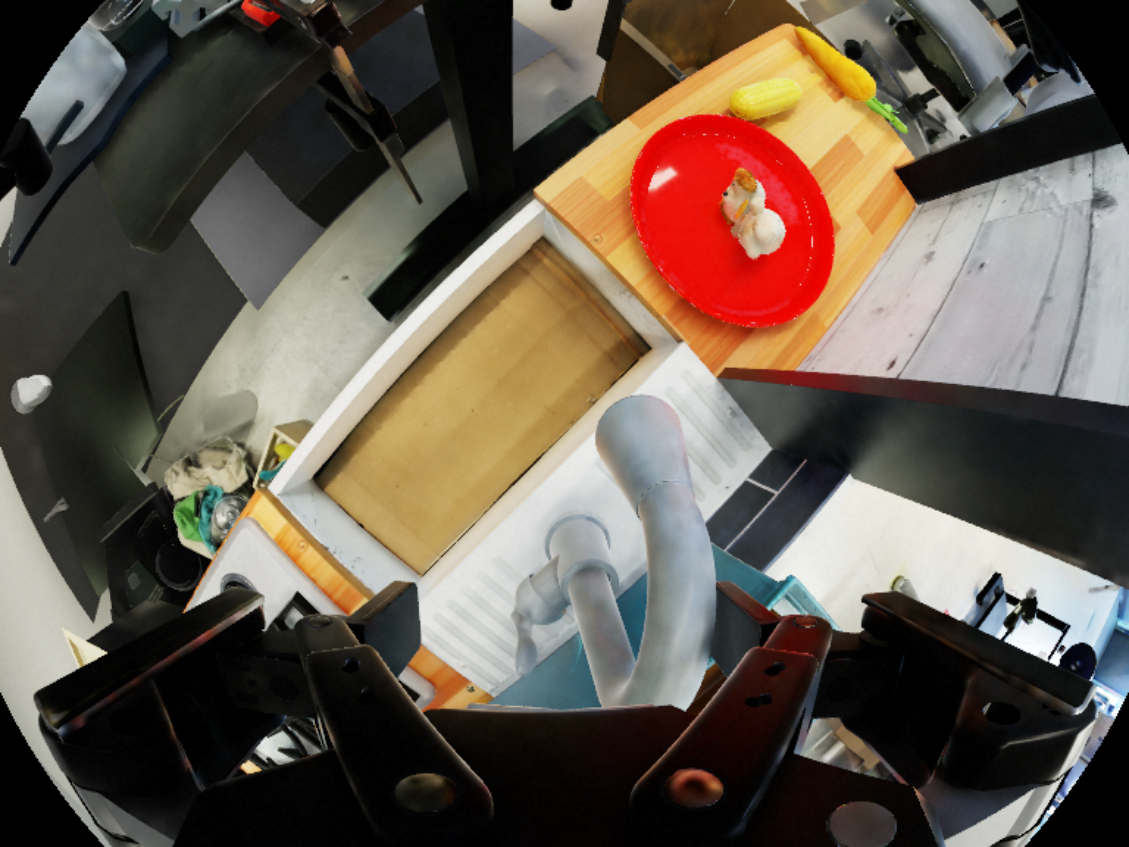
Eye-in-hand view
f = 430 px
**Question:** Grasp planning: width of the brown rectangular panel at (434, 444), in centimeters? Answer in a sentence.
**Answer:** The real-world width of the brown rectangular panel at (434, 444) is close to 14.9 cm.

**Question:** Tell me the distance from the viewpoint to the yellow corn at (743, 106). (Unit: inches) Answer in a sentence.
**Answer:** The z-distance from the camera to the yellow corn at (743, 106) is 10.6 in.

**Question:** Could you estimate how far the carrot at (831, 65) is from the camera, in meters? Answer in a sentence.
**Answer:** The carrot at (831, 65) is at a depth of 0.273 m.

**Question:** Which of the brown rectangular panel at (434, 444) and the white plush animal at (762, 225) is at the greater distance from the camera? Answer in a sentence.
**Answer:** Of the brown rectangular panel at (434, 444) and the white plush animal at (762, 225), the more distant from the viewpoint is the brown rectangular panel.

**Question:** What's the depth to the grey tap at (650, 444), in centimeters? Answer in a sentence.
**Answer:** The z-distance from the camera to the grey tap at (650, 444) is 14.9 cm.

